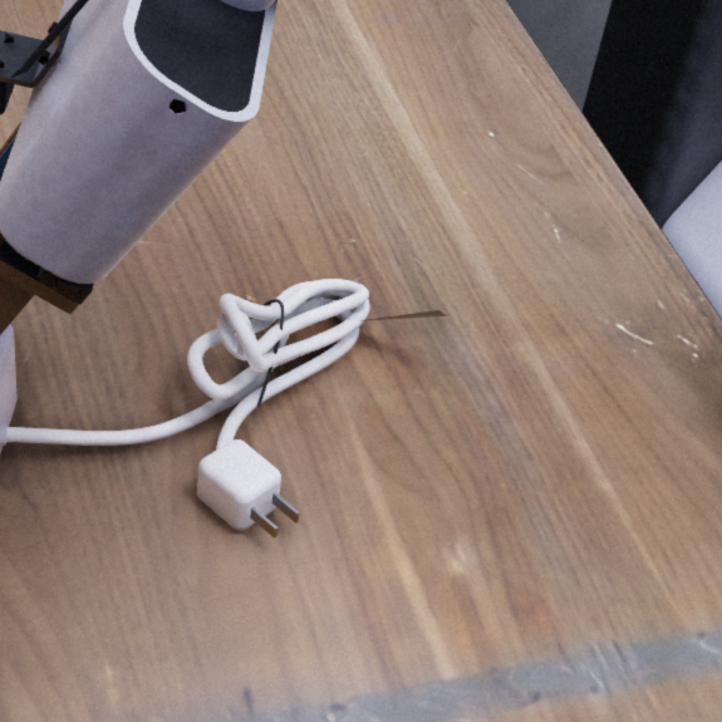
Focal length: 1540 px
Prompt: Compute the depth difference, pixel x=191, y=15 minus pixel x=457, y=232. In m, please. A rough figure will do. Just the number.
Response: -0.35

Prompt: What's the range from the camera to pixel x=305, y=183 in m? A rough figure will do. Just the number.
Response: 0.84

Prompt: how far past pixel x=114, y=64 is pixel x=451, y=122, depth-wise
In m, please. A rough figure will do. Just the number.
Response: 0.45

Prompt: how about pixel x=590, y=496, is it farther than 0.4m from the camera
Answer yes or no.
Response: Yes

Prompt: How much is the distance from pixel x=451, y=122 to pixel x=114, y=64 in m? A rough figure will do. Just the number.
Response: 0.47

